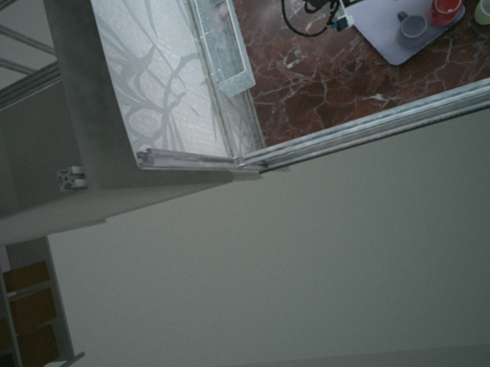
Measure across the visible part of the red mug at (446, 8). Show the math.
Physical size ≈ 8.7 cm
Opposite edges: (432, 1), (457, 14)
Apparent size = sqrt((457 - 432)^2 + (14 - 1)^2) = 28 px
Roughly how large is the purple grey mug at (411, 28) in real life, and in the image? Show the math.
Physical size ≈ 10.7 cm
Opposite edges: (410, 47), (412, 14)
Apparent size = sqrt((412 - 410)^2 + (47 - 14)^2) = 33 px
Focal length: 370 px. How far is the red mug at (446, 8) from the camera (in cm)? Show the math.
Distance from the camera = focal length * physical size / apparent size = 370 * 8.7 / 28 = 115.0 cm
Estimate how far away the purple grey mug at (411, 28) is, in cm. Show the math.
Distance from the camera = focal length * physical size / apparent size = 370 * 10.7 / 33 = 120.0 cm
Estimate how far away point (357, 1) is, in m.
1.153
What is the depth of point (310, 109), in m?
1.409
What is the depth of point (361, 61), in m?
1.335
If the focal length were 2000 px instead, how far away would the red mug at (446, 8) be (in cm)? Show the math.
Distance from the camera = focal length * physical size / apparent size = 2000 * 8.7 / 28 = 621.4 cm
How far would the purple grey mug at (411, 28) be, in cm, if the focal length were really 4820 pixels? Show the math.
Distance from the camera = focal length * physical size / apparent size = 4820 * 10.7 / 33 = 1562.8 cm
